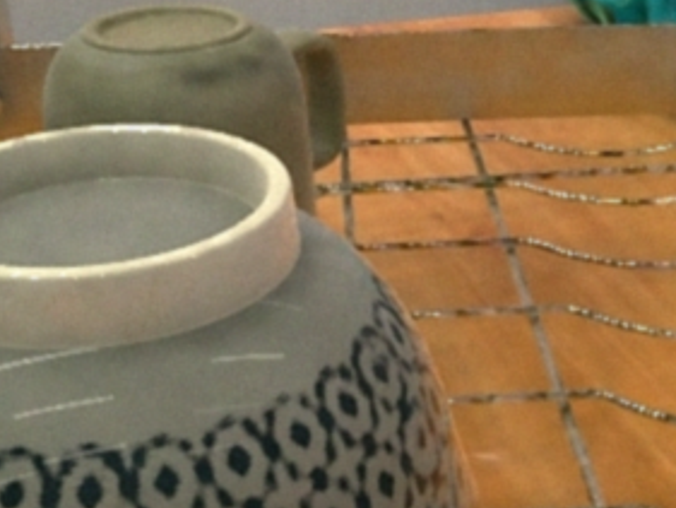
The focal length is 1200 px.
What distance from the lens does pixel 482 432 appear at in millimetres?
318

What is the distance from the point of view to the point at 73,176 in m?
0.20

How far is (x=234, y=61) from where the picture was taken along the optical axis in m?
0.28

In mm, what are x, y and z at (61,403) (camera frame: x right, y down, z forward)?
(-34, 19, 151)

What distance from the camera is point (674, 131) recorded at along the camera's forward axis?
20.63 inches

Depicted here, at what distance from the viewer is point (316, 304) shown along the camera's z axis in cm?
17.0

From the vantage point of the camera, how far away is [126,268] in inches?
6.03

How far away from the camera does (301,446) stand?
0.16 m

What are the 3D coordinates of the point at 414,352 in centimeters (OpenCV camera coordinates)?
(1.2, 1.5, 18.4)

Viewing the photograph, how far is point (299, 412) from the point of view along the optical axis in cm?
15.8

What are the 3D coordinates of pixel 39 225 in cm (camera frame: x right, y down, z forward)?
(-4.4, -0.4, 18.2)

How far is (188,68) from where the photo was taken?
271 millimetres
